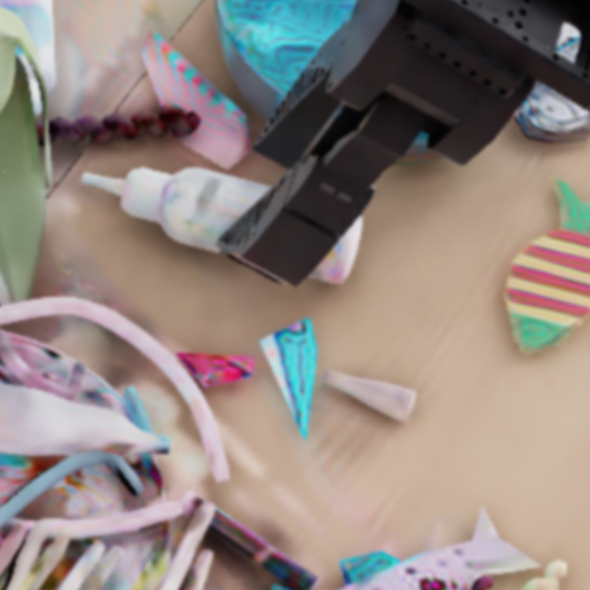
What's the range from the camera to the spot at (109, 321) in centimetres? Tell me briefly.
The spot at (109, 321) sits about 96.7 cm away.
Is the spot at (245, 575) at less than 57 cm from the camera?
no
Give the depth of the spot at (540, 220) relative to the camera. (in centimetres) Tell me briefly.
It's 103.5 cm away.
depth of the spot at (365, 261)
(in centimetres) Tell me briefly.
102.2 cm.
